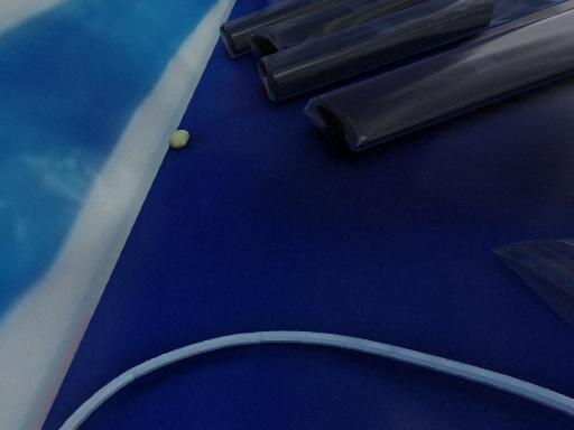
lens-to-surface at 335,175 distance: 169 millimetres.
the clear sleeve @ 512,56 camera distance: 172 millimetres.
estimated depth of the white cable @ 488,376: 86 millimetres.
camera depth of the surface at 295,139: 196 millimetres.
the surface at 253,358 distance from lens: 115 millimetres.
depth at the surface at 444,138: 172 millimetres.
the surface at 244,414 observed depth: 104 millimetres.
